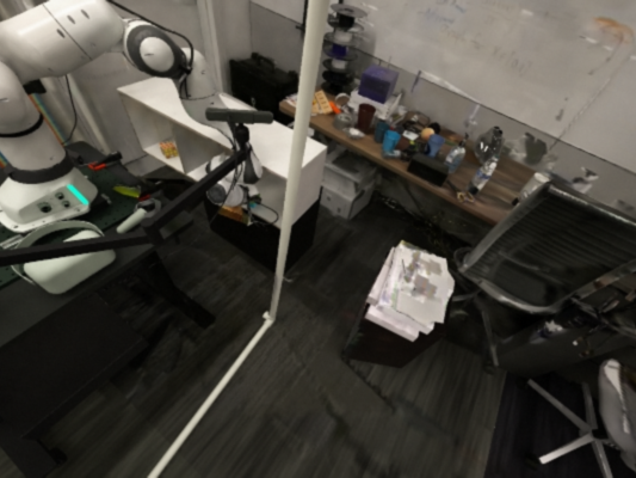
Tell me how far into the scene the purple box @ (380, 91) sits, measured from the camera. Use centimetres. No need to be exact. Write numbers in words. one hundred forty centimetres
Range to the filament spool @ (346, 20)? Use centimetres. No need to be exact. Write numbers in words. one hundred forty-seven centimetres
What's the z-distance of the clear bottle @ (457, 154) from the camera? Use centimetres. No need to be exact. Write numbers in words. one hundred twenty-nine centimetres
